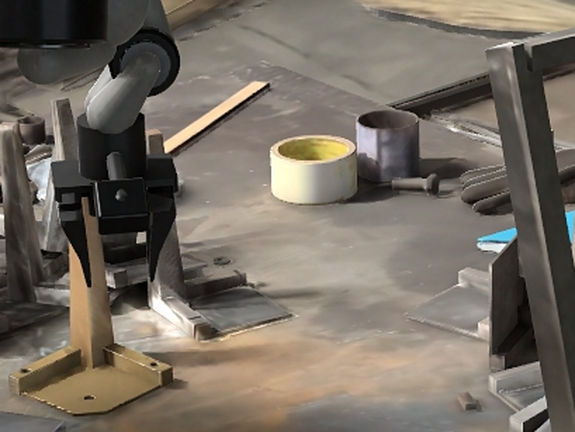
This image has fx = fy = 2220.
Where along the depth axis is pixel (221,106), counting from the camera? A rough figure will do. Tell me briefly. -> The z-distance from the camera to pixel (221,106) is 3.0m.
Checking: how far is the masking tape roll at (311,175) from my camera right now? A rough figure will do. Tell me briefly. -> Seen from the camera, the masking tape roll at (311,175) lies at a depth of 2.6m.
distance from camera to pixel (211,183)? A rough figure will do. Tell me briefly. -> Seen from the camera, pixel (211,183) lies at a depth of 2.7m.
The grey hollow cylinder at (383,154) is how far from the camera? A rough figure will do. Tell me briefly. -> In camera coordinates, the grey hollow cylinder at (383,154) has a depth of 2.7m.
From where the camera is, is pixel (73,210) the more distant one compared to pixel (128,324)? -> no
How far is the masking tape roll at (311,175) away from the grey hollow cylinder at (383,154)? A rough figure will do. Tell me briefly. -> Straight-line distance, the masking tape roll at (311,175) to the grey hollow cylinder at (383,154): 0.1m.
